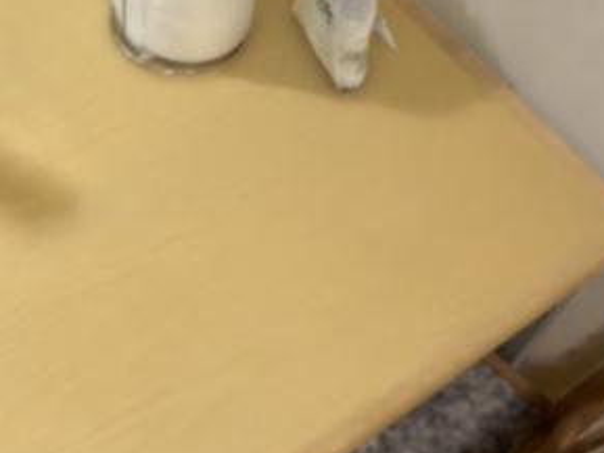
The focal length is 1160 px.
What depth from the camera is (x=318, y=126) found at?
1.22 m

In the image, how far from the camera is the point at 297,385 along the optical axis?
108.3 cm

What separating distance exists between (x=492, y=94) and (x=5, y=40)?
0.53 m

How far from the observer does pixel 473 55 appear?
51.02 inches

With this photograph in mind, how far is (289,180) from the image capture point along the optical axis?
1187 millimetres

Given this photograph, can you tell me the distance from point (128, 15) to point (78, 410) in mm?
424

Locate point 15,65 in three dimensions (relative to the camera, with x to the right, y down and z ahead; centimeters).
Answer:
(-30.6, -17.3, 121.1)

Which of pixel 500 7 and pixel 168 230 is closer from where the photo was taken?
pixel 168 230

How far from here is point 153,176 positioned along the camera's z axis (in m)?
1.17

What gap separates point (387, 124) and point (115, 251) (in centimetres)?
32.1

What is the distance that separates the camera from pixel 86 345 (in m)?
1.07

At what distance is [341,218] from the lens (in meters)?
1.17

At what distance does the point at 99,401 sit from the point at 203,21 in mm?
399

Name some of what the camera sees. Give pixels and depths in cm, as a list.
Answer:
- white bag [333,9]: 117.7 cm

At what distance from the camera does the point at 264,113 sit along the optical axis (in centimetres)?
122.2

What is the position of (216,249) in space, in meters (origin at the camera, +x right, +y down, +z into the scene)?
(-0.084, 0.023, 1.138)
